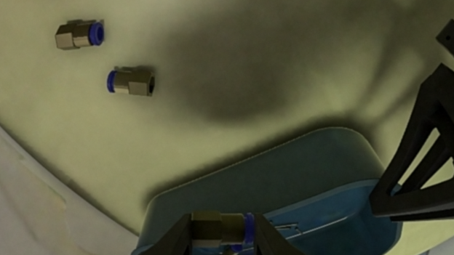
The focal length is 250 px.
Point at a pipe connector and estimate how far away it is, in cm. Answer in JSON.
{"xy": [232, 226], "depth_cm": 10.8}
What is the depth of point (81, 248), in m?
0.205
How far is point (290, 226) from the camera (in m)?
0.265
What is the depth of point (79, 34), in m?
0.124
